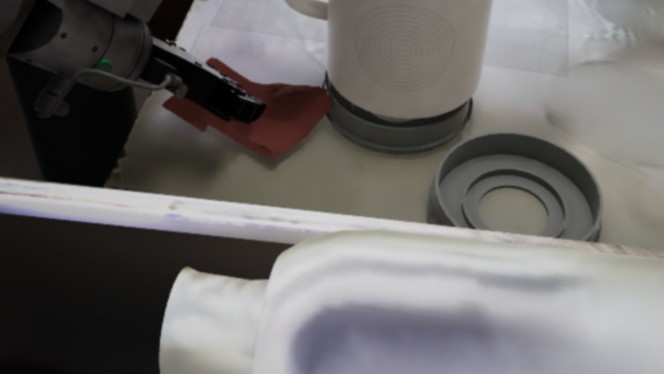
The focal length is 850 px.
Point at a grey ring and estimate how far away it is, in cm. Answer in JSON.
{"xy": [566, 212], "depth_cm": 63.9}
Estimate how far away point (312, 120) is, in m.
0.69
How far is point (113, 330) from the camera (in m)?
0.57
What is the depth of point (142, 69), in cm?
56.1
